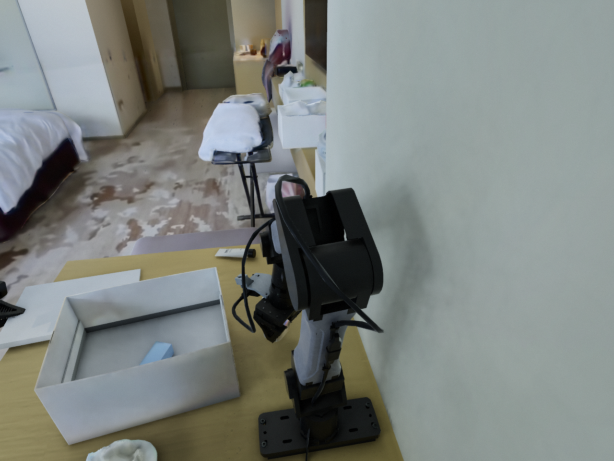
Can you estimate how far the point at (x=103, y=356) is from the point at (x=345, y=424)? Use cm. A rough figure will do.
48
How far apart are the white box at pixel (x=94, y=353) and the point at (x=113, y=432) in real space, point to point? Use cm. A rough figure will do.
16
Depth of the white box at pixel (x=94, y=353) from the viewer? Use cm. A rough figure will do.
73
Is the point at (x=332, y=20) at a shallower depth than the point at (x=513, y=216)?
nope
Distance from camera to the point at (x=345, y=424): does it exceed 30 centimeters?
yep
Determine whether the point at (x=113, y=432) is positioned at a distance of less than 100 centimeters from the camera.
yep
In this image, which is closer: the point at (x=427, y=297) or the point at (x=103, y=356)?
point at (x=427, y=297)
